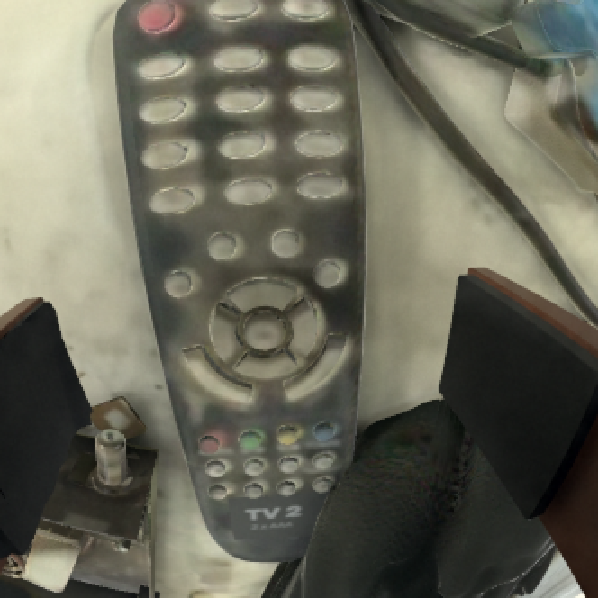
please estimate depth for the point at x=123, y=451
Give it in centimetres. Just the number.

9.3

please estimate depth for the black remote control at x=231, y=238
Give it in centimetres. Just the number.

8.1

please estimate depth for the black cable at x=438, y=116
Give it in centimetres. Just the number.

8.8

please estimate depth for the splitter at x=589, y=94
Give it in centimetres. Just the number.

6.8

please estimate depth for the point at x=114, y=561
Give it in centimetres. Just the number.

13.6

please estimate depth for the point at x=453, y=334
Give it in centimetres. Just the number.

6.8

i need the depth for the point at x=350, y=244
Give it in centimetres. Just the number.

8.7

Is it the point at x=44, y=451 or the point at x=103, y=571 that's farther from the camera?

point at x=103, y=571

